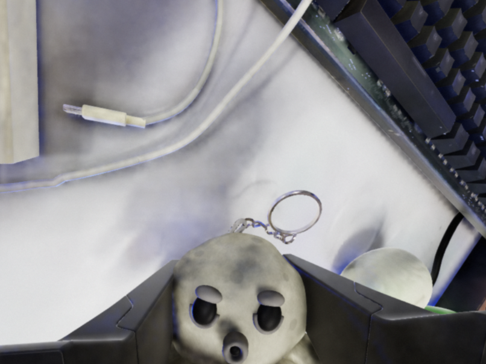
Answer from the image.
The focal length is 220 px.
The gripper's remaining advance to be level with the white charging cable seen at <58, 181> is 1.6 centimeters.
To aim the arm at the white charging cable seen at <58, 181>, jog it 8.1 centimeters to the left and 4.0 centimeters up.
